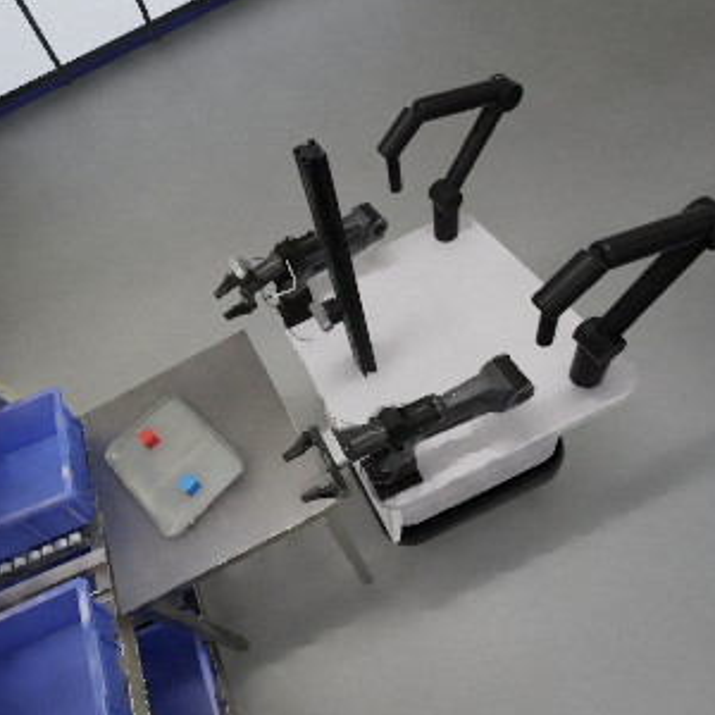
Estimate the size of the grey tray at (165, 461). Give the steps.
True span ≈ 25.9 cm
Opposite edges: (135, 500), (209, 426)
Apparent span = √((209 - 135)² + (500 - 426)²) = 105 px
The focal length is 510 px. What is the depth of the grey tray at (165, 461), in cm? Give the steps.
Distance = focal length × true span / apparent span = 510 × 25.9 / 105 = 125.8 cm
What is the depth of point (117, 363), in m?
2.720
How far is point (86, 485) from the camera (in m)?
1.347
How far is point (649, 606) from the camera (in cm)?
153.7
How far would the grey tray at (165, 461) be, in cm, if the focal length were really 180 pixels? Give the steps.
Distance = focal length × true span / apparent span = 180 × 25.9 / 105 = 44.4 cm
